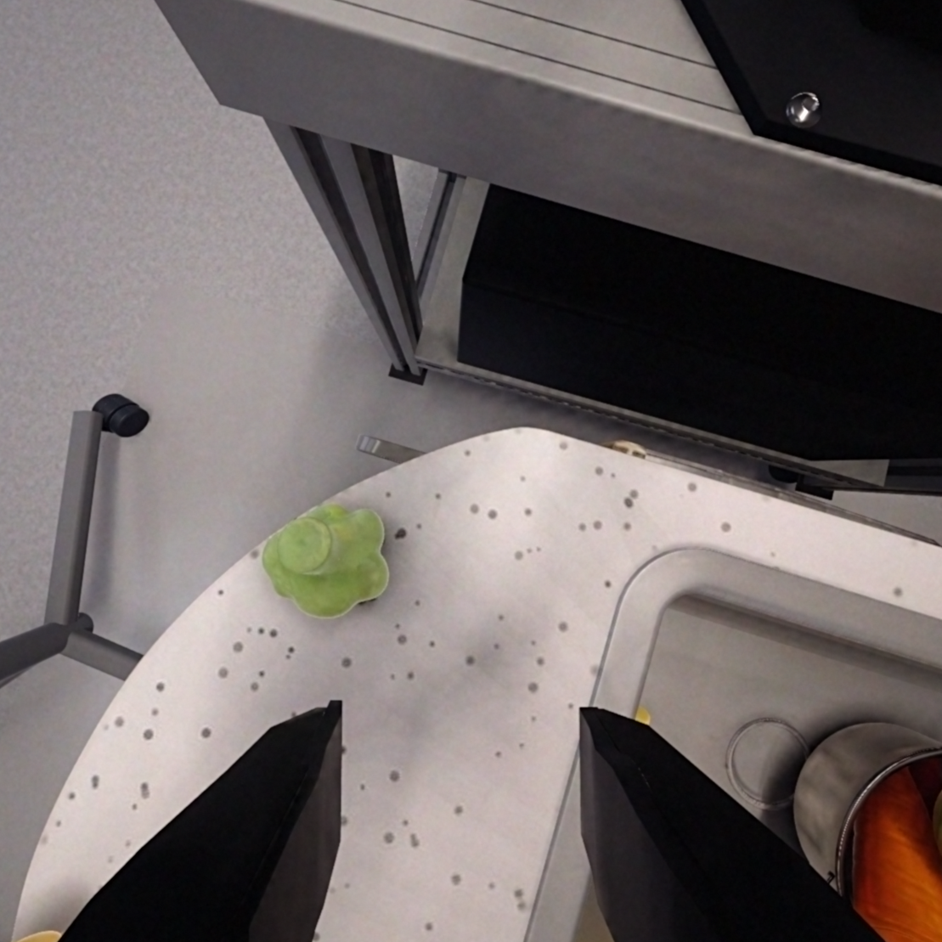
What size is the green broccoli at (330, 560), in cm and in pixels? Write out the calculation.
Physical size: about 3.6 cm
Edge pixels: (274, 590), (383, 533)
Size in pixels = sqrt((383 - 274)^2 + (590 - 533)^2) = 123 px
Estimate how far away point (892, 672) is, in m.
0.199
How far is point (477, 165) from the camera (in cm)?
14.3
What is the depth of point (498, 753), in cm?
13.4
